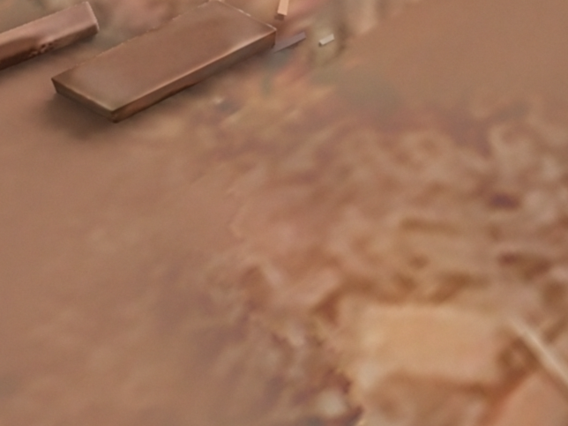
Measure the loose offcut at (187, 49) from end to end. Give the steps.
True span ≈ 4.7 cm
Edge pixels: (76, 104), (254, 18)
Apparent span = √((254 − 76)² + (104 − 18)²) = 198 px
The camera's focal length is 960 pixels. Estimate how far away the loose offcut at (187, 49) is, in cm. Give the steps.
Distance = focal length × true span ÷ apparent span = 960 × 4.7 ÷ 198 = 22.8 cm
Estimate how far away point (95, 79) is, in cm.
22.3
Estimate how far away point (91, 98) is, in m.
0.22
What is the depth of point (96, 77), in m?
0.22
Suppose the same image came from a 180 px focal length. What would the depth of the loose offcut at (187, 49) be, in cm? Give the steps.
Distance = focal length × true span ÷ apparent span = 180 × 4.7 ÷ 198 = 4.3 cm
